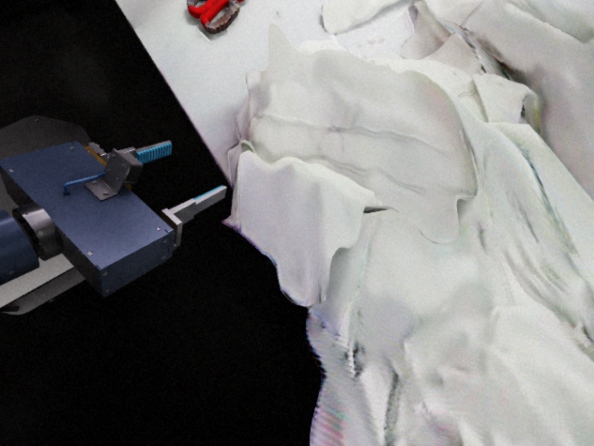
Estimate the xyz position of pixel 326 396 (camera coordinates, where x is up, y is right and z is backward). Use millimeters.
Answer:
(-295, 50, -580)

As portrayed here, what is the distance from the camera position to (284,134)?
625 millimetres

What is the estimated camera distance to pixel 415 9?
2.587 ft

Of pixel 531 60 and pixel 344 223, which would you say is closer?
pixel 344 223

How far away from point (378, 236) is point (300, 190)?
0.163 m

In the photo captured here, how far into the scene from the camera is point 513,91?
0.644 m

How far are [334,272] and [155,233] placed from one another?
0.365 meters

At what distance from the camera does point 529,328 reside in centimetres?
55.8

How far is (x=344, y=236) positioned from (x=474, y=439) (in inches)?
14.53

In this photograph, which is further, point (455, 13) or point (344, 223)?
point (455, 13)

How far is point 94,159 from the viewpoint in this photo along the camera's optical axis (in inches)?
14.15

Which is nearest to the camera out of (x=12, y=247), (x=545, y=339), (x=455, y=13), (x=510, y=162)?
(x=12, y=247)

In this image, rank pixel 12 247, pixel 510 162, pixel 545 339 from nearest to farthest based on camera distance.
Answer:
pixel 12 247, pixel 545 339, pixel 510 162

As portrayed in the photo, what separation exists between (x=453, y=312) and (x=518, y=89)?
0.432 metres

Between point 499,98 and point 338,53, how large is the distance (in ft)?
1.039

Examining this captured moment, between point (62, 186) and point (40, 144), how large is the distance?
1.015m

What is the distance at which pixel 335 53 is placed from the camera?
1.986 ft

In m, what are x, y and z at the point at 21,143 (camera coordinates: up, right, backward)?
(0.256, -0.886, -1.106)

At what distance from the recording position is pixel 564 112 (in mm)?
629

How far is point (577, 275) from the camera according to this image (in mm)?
630

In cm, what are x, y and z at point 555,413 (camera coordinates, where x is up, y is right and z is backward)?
(-28.1, 38.1, -50.3)

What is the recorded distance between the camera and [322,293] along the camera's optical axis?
22.96 inches

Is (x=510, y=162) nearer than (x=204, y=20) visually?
Yes
